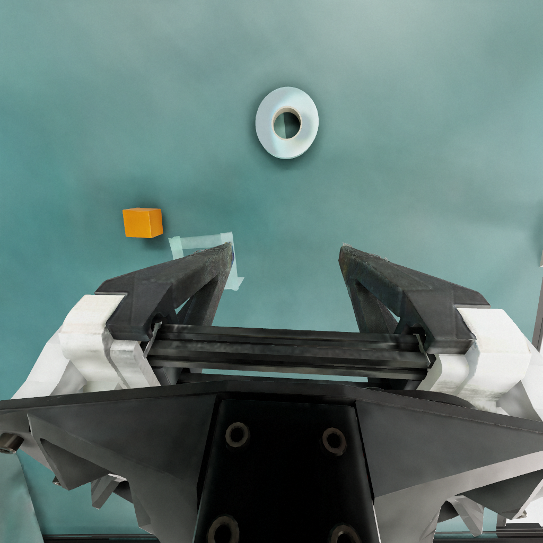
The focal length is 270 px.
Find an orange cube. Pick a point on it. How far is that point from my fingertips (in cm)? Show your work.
Where the fingertips would meet: pixel (286, 253), depth ≈ 16.2 cm
Orange cube: pixel (142, 217), depth ≈ 24.1 cm
Ahead = object depth − fingertip depth = 24.1 − 16.2 = 7.9 cm
Right of the fingertips ≈ -12.5 cm
Down from the fingertips ≈ -3.8 cm
Straight-line distance = √(ahead² + right² + down²) = √(7.9² + (-12.5)² + (-3.8)²) = 15.3 cm
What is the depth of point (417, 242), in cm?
25.9
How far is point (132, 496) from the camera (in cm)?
6.3
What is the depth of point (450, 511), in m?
0.083
